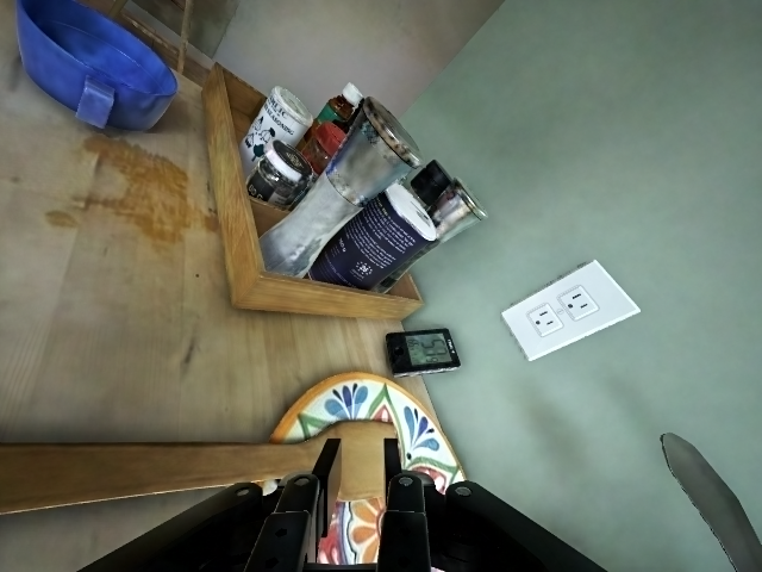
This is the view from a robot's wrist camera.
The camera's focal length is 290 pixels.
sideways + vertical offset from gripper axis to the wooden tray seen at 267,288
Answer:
left 9.2 centimeters, then up 9.4 centimeters
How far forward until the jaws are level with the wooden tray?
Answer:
10.5 centimeters
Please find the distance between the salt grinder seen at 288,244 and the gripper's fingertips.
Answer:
19.2 centimeters
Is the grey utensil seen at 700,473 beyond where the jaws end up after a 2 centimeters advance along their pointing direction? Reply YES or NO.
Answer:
YES
